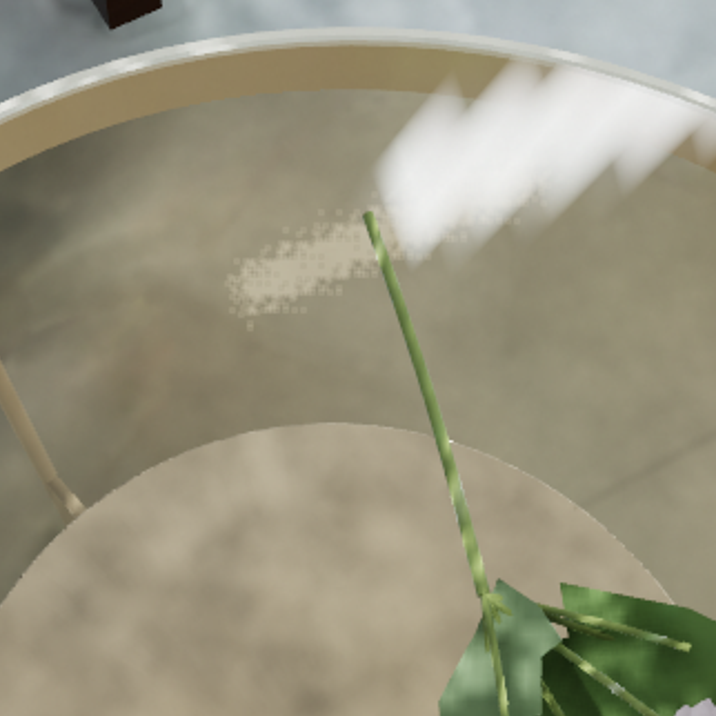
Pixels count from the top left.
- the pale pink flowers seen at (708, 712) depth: 30.2 centimeters.
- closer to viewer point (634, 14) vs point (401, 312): Point (401, 312).
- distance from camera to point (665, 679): 34.4 centimeters.
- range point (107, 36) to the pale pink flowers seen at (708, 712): 92.6 centimeters.
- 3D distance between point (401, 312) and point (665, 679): 16.0 centimeters.
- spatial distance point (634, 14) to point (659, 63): 5.8 centimeters.
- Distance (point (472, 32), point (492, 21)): 2.4 centimeters.
